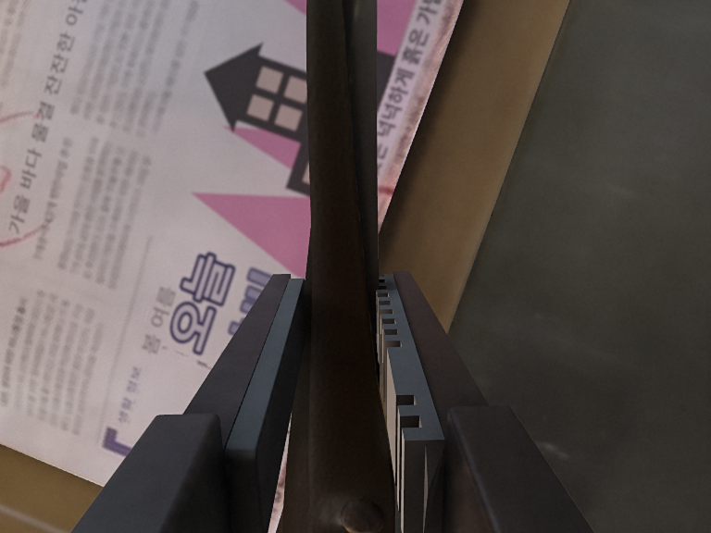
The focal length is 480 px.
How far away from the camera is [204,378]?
0.187 metres

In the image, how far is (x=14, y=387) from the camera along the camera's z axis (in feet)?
0.646

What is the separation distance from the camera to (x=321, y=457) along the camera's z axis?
0.095 meters

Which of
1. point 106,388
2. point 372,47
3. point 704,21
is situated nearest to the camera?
point 372,47

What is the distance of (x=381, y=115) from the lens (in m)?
0.168

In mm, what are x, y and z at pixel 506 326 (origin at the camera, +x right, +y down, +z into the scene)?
(57, 22, 179)

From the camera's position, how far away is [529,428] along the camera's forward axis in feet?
0.595

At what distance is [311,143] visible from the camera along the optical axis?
0.266ft

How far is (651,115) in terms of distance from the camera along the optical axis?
6.59 inches

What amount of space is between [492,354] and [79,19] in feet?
0.650

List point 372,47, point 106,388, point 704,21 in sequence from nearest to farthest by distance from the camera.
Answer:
point 372,47 → point 704,21 → point 106,388

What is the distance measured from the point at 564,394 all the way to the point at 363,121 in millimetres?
143

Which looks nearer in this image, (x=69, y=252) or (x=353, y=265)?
(x=353, y=265)

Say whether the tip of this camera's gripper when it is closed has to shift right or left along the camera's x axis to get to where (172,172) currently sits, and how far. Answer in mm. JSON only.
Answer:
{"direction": "left", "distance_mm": 65}

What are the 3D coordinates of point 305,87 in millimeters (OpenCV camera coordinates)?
(-18, -64, 170)

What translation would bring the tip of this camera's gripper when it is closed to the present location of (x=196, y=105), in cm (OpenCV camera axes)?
(-5.5, -6.6, 7.6)

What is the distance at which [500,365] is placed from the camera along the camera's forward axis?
0.592 ft

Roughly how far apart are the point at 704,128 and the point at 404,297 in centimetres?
15.0

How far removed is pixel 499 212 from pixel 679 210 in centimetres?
6.2

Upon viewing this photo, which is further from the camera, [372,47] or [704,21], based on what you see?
[704,21]

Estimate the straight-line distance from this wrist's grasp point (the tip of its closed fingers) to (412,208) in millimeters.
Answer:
89

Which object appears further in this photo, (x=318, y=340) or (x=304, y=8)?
(x=304, y=8)

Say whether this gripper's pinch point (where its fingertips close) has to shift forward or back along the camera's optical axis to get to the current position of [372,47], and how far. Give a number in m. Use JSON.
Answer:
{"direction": "back", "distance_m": 0.019}

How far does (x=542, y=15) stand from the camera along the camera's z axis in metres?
0.168

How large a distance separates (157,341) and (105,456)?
0.056 meters

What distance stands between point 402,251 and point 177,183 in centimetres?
8.7

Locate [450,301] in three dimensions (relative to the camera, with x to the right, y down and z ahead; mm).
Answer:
(36, 13, 180)
